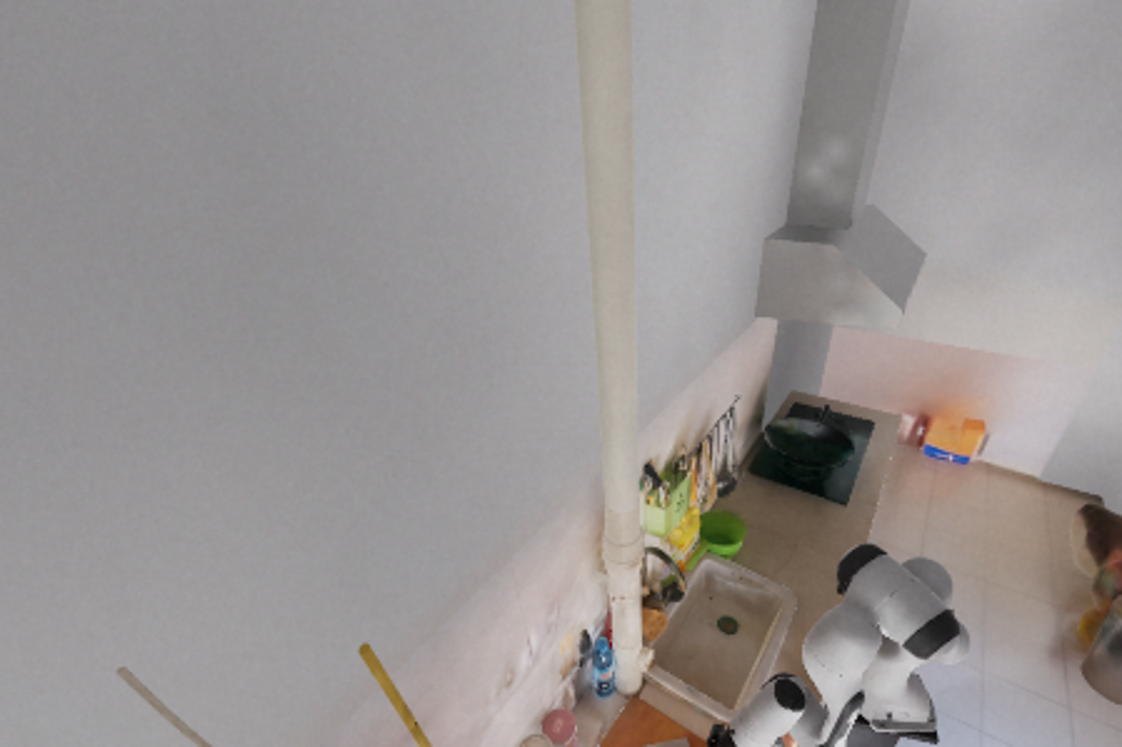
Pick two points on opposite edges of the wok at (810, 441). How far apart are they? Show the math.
Real size ≈ 31.8 cm
Opposite edges: (775, 452), (843, 432)
Size in the image = √((843 − 775)² + (452 − 432)²) = 71 px
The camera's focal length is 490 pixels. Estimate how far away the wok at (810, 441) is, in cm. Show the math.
Distance = focal length × real size ÷ size in the image = 490 × 31.8 ÷ 71 = 219.5 cm
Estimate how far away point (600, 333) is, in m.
0.805
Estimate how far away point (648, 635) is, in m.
1.428
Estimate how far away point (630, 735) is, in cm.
127.5
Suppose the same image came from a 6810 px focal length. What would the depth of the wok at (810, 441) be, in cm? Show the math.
Distance = focal length × real size ÷ size in the image = 6810 × 31.8 ÷ 71 = 3050.1 cm
